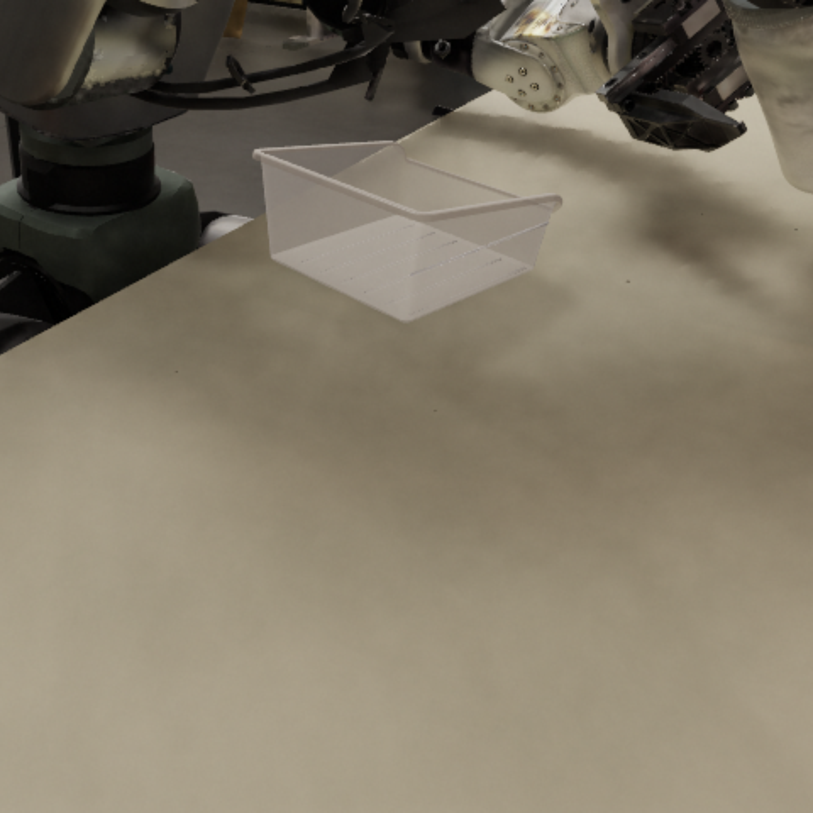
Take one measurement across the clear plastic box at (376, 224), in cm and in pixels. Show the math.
Real size ≈ 12.2 cm
Opposite edges: (264, 188), (524, 272)
Size in pixels = √((524 − 264)² + (272 − 188)²) = 273 px
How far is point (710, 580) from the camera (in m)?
0.261
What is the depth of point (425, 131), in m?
0.624
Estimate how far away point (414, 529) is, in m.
0.276
